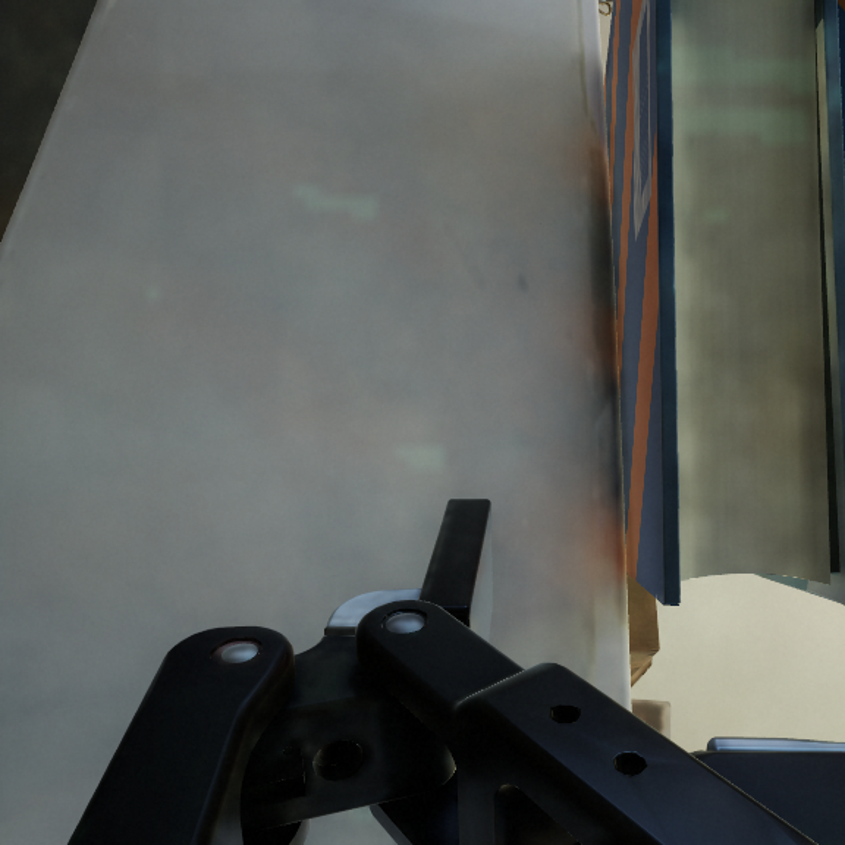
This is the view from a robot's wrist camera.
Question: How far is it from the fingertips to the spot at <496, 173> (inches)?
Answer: 5.1 inches

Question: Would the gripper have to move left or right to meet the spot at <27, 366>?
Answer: Left

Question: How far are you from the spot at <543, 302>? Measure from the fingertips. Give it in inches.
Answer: 3.5 inches

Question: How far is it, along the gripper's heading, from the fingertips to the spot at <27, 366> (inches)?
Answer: 1.1 inches

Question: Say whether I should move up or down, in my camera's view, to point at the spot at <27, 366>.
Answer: Up

